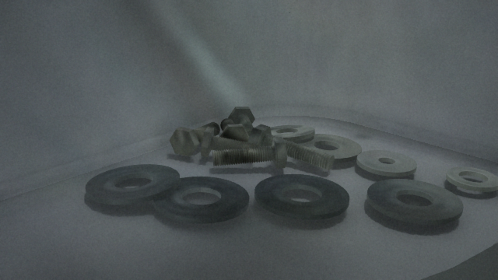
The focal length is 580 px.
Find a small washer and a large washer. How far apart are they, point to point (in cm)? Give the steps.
Small washer: pixel (400, 164), depth ≈ 20.5 cm
Large washer: pixel (270, 187), depth ≈ 18.1 cm
Offset in the image plane ≈ 4.7 cm
Depth offset = 20.5 − 18.1 = 2.4 cm
Total distance = √(offset in the image plane² + depth offset²) = √(4.7² + 2.4²) = 5.3 cm
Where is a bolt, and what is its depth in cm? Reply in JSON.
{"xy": [292, 147], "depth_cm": 20.7}
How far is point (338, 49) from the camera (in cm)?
25.3
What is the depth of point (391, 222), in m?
0.17
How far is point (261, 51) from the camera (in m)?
0.25
